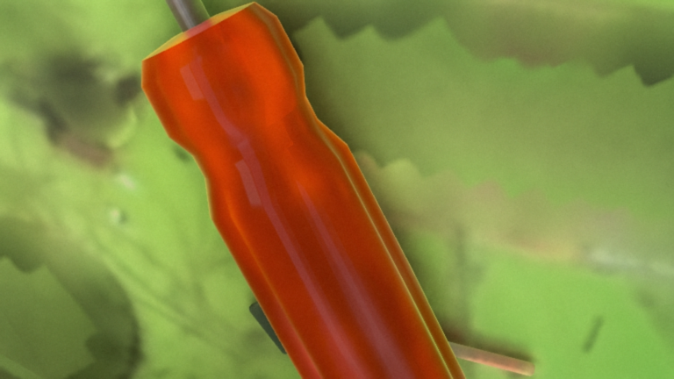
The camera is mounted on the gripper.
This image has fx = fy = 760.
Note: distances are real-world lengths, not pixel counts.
Q: how far is it pixel (284,336) to pixel (448,25)
Roughly is fine.
A: 3 in.
Q: Are the camera and the red handled screwdriver near (312,201) less than 3 in apart? Yes or no?
A: No.
Q: Out of pixel (21,268) and pixel (284,336), which one is the farther away?
A: Pixel (21,268).
Q: Could you estimate how far pixel (4,269) is from the camera? Roughly is fine.
A: 7 in.
Q: How far back from the lens is pixel (405,43)? Roughly is fine.
A: 6 in.
Q: I'd like the distance from the camera to pixel (448,25). Roughly is fine.
A: 6 in.
Q: How far does the camera sit from pixel (369,313)? Roughly is fine.
A: 6 in.
Q: Camera distance of pixel (487,196)? Roughly is fine.
A: 7 in.
